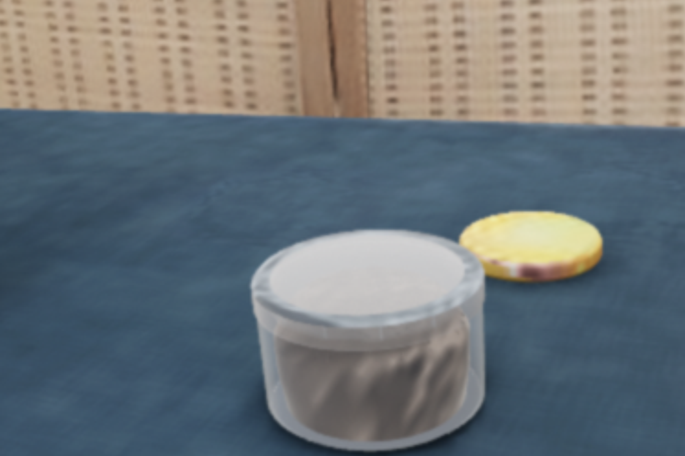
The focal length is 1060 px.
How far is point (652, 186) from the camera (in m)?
0.427
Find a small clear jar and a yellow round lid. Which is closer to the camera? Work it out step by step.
Small clear jar: at (393, 405), depth ≈ 26.1 cm
Yellow round lid: at (516, 249), depth ≈ 36.0 cm
Comparison: 26.1 < 36.0
Closer to the camera: small clear jar
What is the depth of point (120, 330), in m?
0.349
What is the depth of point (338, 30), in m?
0.932
